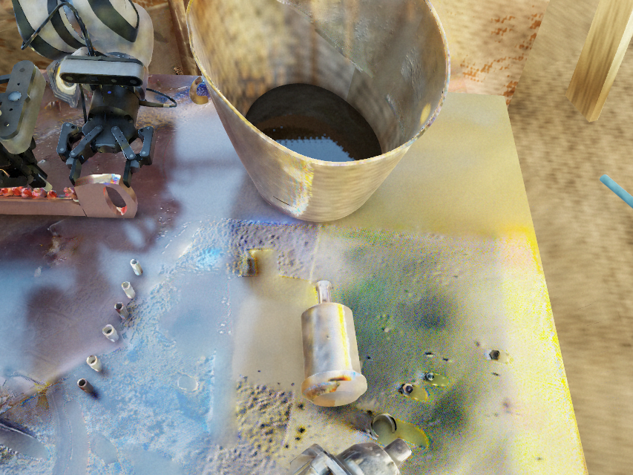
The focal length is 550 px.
The fuel filter at x=338, y=369 sits 70 cm from the camera.
The spot at pixel x=243, y=99 lies at roughly 95 cm from the camera.
The real-world distance between the spot at pixel x=243, y=99 and the spot at pixel x=372, y=53 is approximately 23 cm.
The camera's distance to the spot at pixel x=372, y=53 comes out to 91 cm.
The z-distance from the camera to the spot at pixel x=145, y=158 is 85 cm.
